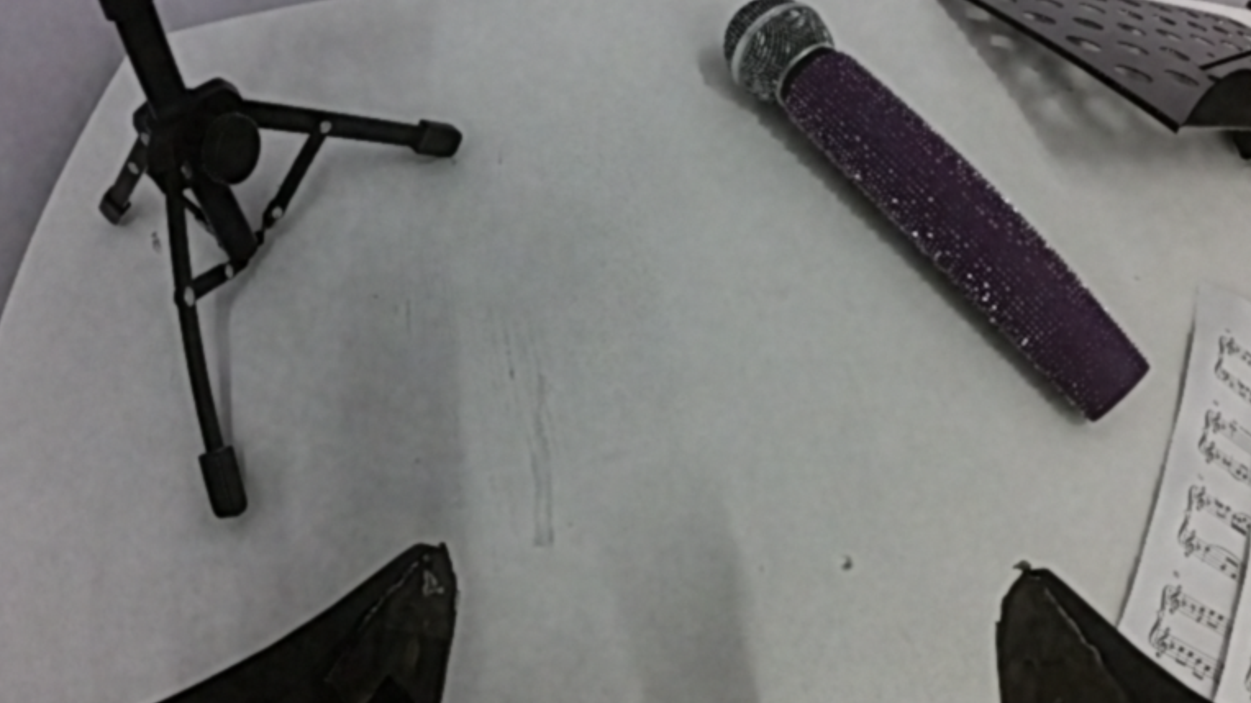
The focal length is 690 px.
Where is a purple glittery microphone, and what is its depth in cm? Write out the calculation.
Pixel: (927, 210)
Edges: (903, 232), (970, 163)
Span in pixels = √((970 - 903)² + (232 - 163)²) = 96 px
Physical span ≈ 3.8 cm
Distance = focal length · physical span / span in pixels = 690 · 3.8 / 96 = 27.3 cm
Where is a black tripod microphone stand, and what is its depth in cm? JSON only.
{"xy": [172, 145], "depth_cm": 15.8}
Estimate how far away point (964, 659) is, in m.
0.171
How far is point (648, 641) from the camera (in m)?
0.168
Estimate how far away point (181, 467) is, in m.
0.173
